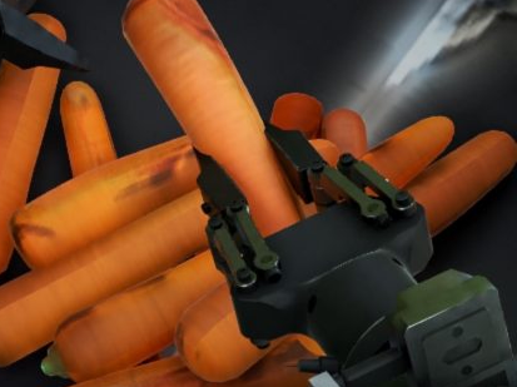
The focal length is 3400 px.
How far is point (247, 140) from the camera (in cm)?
152.3
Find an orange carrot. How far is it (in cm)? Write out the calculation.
Pixel: (205, 64)
Opposite edges: (184, 128), (246, 89)
Size in the image = √((246 − 184)² + (128 − 89)²) = 73 px
True size ≈ 3.3 cm
Depth = focal length × true size / size in the image = 3400 × 3.3 / 73 = 153.7 cm
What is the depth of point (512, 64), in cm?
181.3
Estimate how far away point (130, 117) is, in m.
1.817
